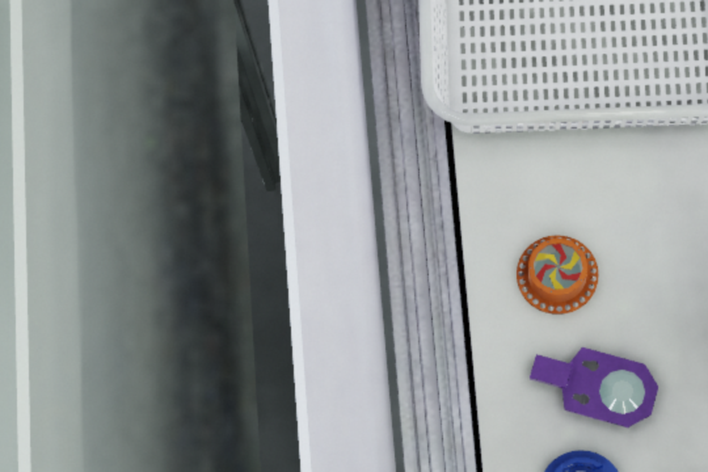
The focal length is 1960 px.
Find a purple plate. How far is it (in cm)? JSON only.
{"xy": [618, 391], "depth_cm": 185.8}
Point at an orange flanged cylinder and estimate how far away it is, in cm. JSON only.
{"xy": [542, 270], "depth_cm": 188.7}
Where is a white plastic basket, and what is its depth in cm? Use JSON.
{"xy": [449, 60], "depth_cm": 198.0}
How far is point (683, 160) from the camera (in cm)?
194.6
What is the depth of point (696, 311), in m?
1.897
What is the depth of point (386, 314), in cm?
270.1
